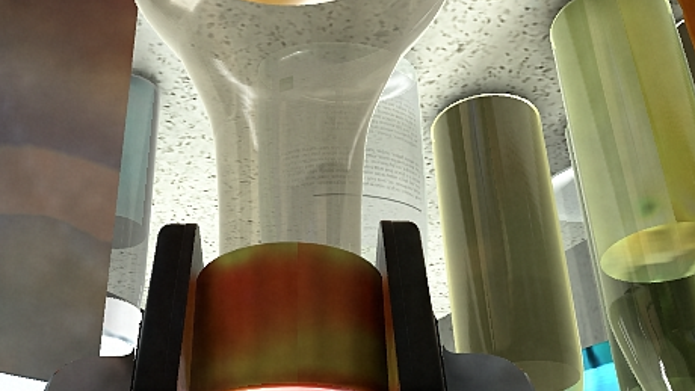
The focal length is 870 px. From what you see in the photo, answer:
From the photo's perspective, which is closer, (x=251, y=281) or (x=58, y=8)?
(x=251, y=281)

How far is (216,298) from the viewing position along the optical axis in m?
0.13

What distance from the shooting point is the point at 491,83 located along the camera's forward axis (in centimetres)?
50.2

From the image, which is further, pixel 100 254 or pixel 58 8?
pixel 58 8

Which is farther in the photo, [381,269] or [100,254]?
[100,254]

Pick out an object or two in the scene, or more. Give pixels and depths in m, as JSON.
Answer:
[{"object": "oil bottle", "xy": [528, 287], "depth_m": 0.438}]

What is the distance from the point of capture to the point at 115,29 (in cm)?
21.3

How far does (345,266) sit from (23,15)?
113 millimetres

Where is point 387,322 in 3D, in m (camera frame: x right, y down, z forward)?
(0.006, 0.019, 0.130)

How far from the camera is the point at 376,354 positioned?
127 mm

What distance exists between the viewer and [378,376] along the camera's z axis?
12.5 cm

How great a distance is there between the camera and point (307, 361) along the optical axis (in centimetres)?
11.9

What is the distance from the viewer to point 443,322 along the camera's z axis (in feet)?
2.54

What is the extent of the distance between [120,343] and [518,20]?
258 millimetres

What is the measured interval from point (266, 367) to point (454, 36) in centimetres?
37.2

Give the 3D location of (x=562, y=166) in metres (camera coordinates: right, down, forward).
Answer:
(0.140, -0.018, 0.578)

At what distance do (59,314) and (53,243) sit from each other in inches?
0.61

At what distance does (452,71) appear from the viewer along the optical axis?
491 mm
